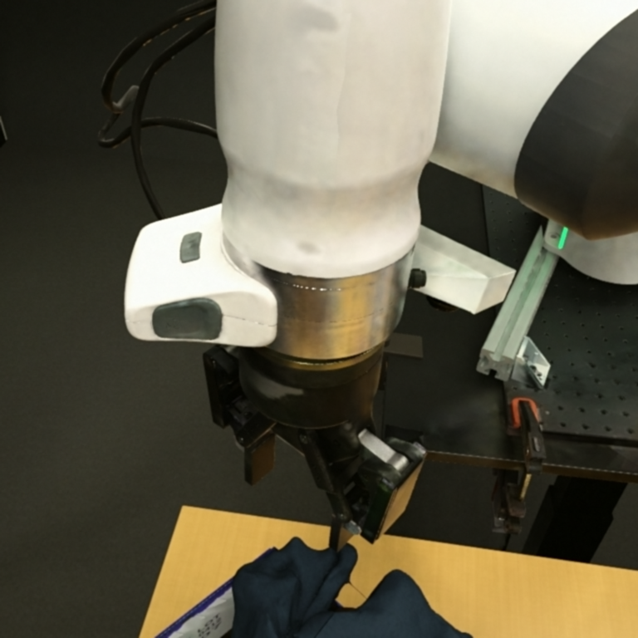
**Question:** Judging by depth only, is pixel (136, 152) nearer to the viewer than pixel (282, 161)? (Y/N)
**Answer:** N.

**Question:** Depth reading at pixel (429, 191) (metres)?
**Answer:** Roughly 1.217 m.

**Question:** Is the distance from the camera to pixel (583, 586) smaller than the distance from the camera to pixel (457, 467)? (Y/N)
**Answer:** Y.

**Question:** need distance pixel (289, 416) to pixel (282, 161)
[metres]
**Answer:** Roughly 0.143 m.

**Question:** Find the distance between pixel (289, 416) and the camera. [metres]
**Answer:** Roughly 0.356 m.

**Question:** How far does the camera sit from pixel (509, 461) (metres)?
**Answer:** Roughly 0.814 m.

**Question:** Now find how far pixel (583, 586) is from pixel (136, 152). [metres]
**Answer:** Roughly 0.681 m.

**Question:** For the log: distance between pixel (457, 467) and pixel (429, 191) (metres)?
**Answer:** Roughly 0.847 m.

